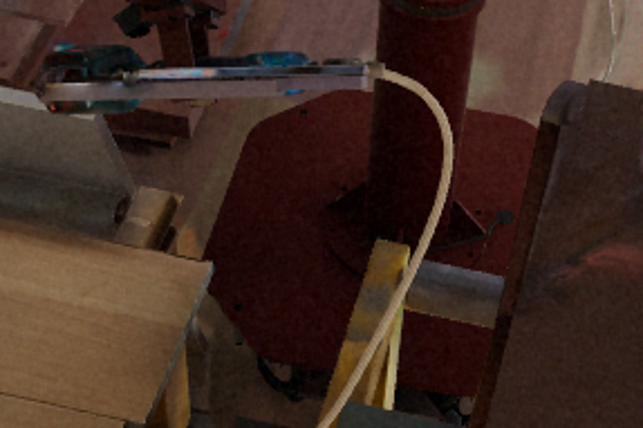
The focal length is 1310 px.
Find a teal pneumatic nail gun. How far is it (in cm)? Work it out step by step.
Pixel: (68, 88)
Edges: (31, 82), (384, 68)
Apparent size = sqrt((384 - 31)**2 + (82 - 68)**2) = 353 px
Real size ~ 27.3 cm
Distance = focal length * real size / apparent size = 1310 * 27.3 / 353 = 101.3 cm
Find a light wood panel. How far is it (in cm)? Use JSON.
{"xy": [19, 301], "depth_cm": 135.1}
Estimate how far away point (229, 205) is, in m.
2.00
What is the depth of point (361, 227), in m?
1.98
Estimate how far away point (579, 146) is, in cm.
114.3
